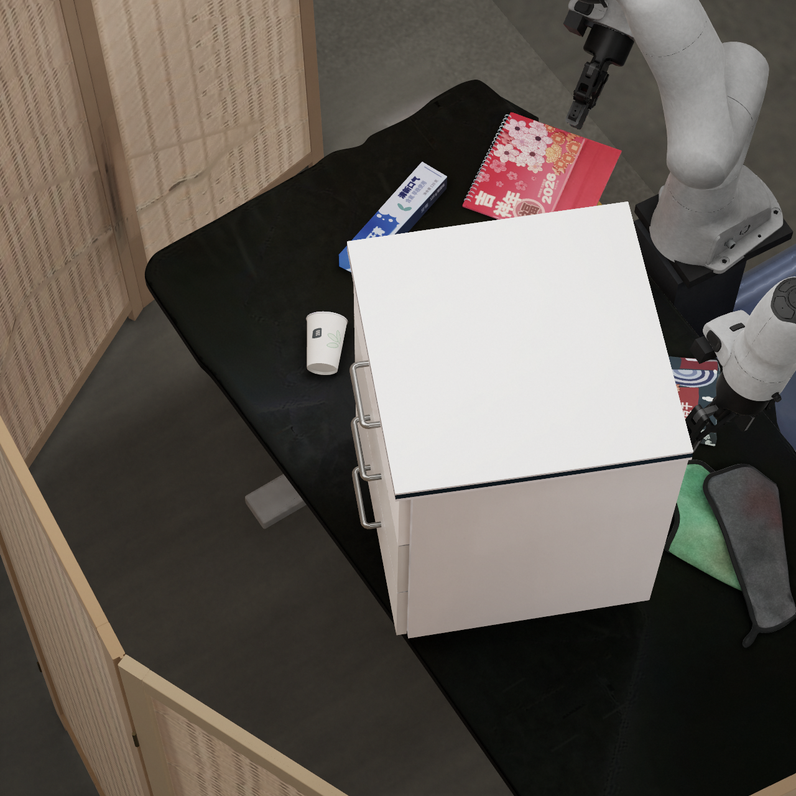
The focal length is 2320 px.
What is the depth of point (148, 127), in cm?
418.4
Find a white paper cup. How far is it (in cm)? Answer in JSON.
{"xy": [323, 323], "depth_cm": 371.1}
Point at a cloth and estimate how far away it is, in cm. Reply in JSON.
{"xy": [737, 535], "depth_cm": 358.9}
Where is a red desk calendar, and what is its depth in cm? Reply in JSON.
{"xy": [547, 183], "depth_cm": 390.1}
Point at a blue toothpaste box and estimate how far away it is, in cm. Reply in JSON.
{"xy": [407, 216], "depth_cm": 383.5}
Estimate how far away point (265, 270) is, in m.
3.828
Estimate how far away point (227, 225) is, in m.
3.868
